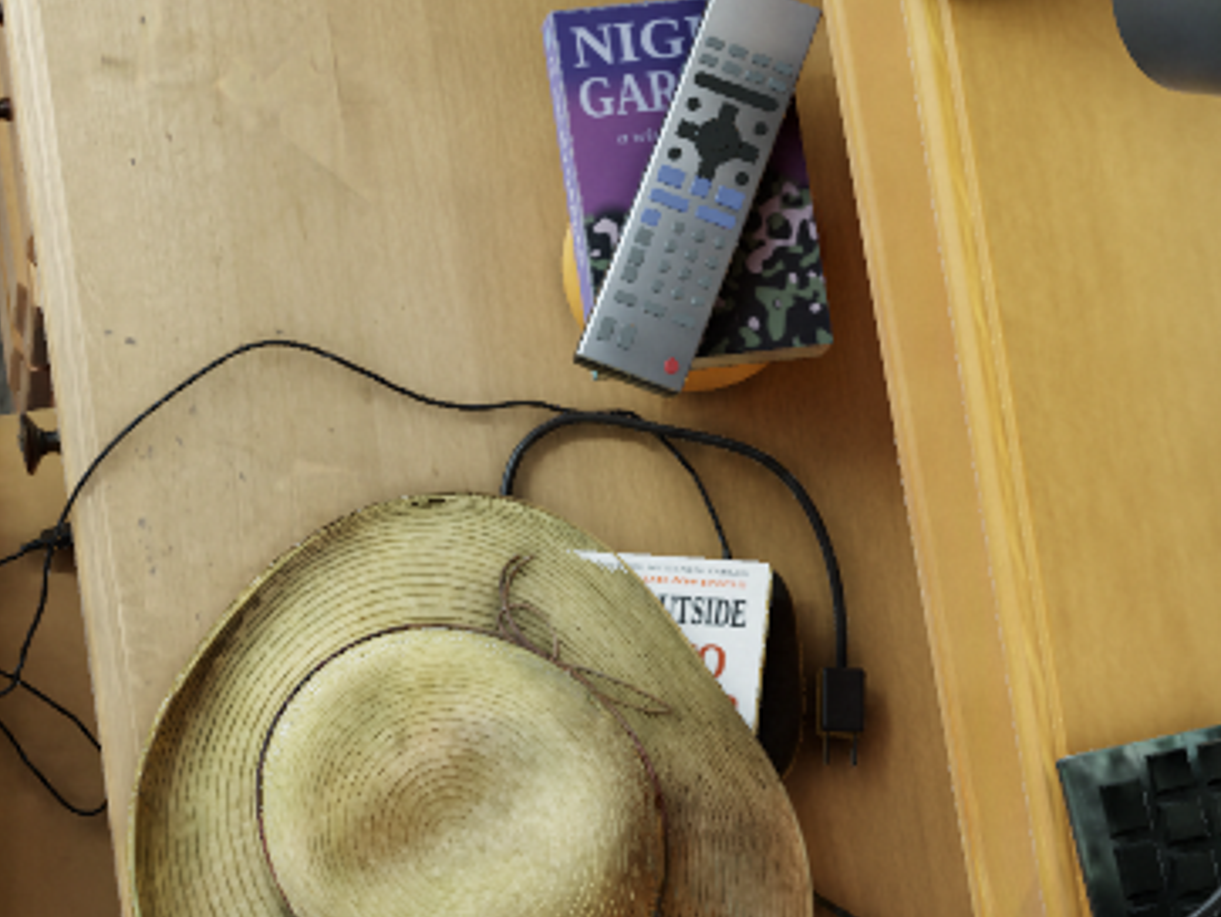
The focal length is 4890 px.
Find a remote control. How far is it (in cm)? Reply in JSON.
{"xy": [639, 328], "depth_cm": 215.8}
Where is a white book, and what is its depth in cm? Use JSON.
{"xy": [699, 595], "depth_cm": 217.9}
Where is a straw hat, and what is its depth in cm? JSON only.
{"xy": [571, 871], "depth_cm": 207.2}
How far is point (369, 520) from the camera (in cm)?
222.5
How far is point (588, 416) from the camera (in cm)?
223.6
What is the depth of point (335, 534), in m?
2.226
